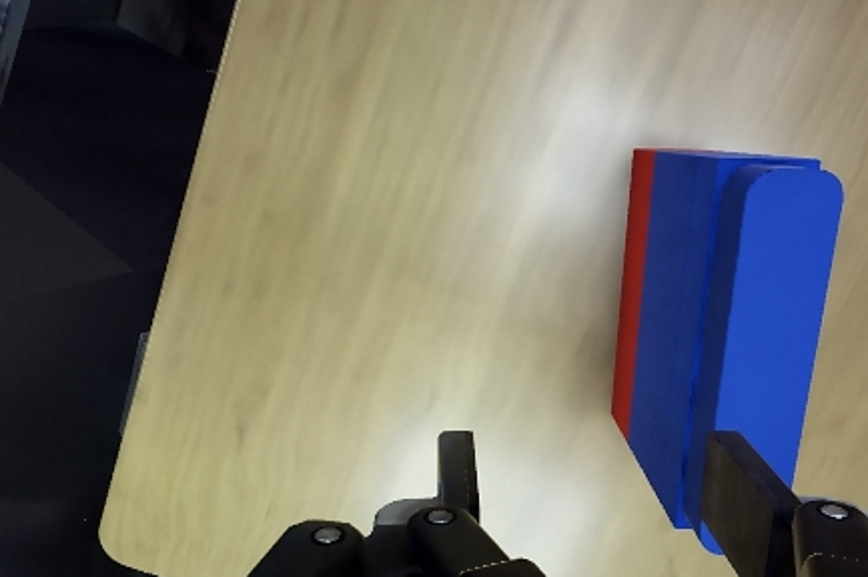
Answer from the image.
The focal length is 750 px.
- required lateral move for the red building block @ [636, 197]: Right
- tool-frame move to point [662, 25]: Right: 57 mm, up: 116 mm, forward: 191 mm
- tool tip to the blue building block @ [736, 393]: 79 mm
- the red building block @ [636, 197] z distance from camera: 326 mm
